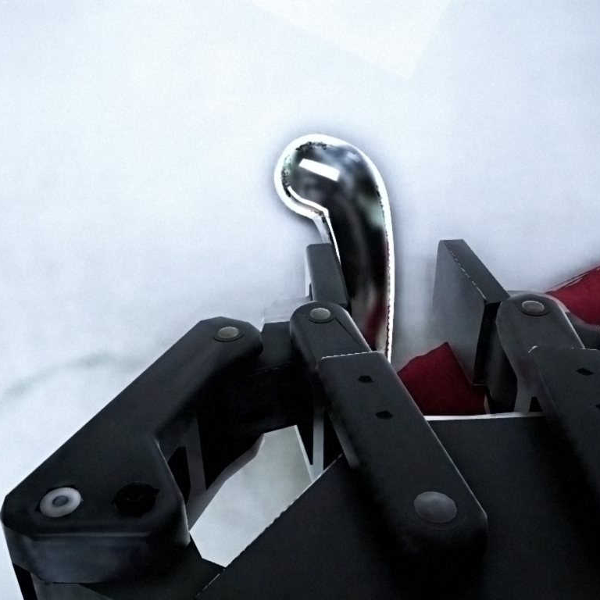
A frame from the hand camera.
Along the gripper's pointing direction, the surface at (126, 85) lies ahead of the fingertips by 28 mm.
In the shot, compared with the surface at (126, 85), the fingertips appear lower.
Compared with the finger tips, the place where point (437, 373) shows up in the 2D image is lower.
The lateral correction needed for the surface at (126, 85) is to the left.
